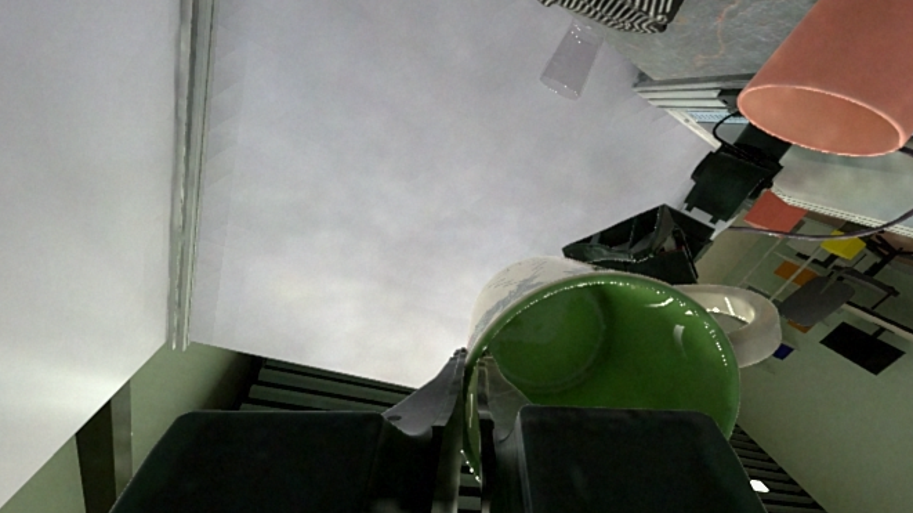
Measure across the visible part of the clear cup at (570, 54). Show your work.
Physical span: about 7.0 cm
Edges: (555, 47), (593, 66)
Apparent span = sqrt((593 - 555)^2 + (66 - 47)^2) = 42 px
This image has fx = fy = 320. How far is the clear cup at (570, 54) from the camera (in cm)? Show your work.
Distance from the camera = focal length * physical span / apparent span = 320 * 7.0 / 42 = 53.3 cm
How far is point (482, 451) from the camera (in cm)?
5.9
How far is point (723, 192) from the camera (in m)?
0.44
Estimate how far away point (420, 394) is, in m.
0.09
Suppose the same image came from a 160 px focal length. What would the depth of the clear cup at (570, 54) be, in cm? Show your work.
Distance from the camera = focal length * physical span / apparent span = 160 * 7.0 / 42 = 26.7 cm
